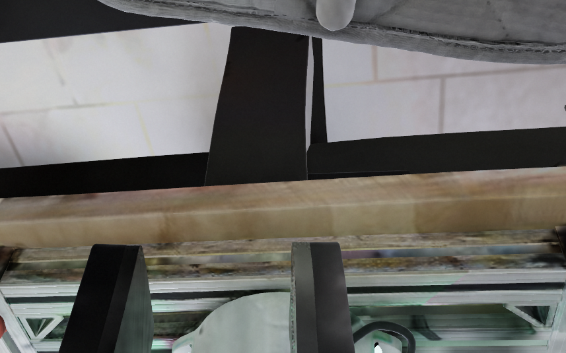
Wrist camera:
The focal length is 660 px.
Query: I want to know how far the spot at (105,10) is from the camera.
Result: 14.9 inches
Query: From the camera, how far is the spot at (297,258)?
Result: 3.7 inches
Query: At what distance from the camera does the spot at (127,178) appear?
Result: 22.3 inches
